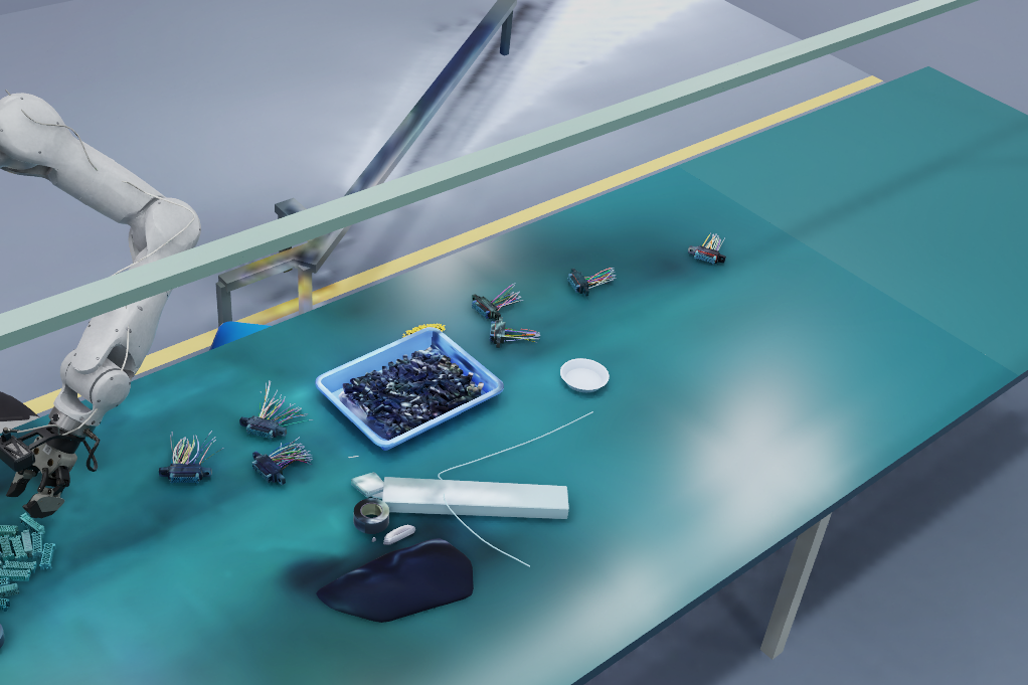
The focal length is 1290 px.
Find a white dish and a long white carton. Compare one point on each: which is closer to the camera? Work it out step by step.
White dish: pixel (583, 378), depth ~ 274.6 cm
Long white carton: pixel (526, 502), depth ~ 240.4 cm
Depths: 240.4 < 274.6
Closer to the camera: long white carton
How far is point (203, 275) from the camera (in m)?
1.627
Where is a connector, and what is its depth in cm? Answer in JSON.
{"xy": [263, 463], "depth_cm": 240.5}
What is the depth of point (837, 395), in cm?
281.0
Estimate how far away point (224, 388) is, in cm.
258.8
